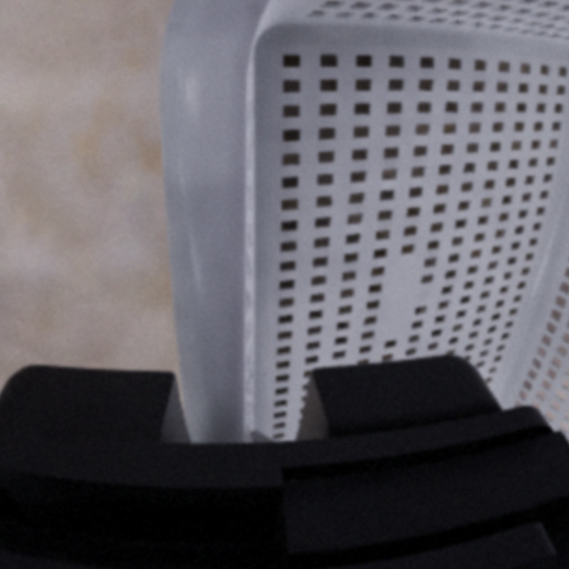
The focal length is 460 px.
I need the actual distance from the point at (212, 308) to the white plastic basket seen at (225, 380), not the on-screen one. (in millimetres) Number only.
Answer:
20
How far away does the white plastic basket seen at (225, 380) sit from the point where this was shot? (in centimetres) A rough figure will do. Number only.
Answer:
10
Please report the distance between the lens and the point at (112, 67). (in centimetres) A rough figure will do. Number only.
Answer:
15
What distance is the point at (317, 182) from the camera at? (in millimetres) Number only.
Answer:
204
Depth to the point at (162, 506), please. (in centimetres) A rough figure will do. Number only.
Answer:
4
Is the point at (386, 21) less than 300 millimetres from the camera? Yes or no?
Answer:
yes
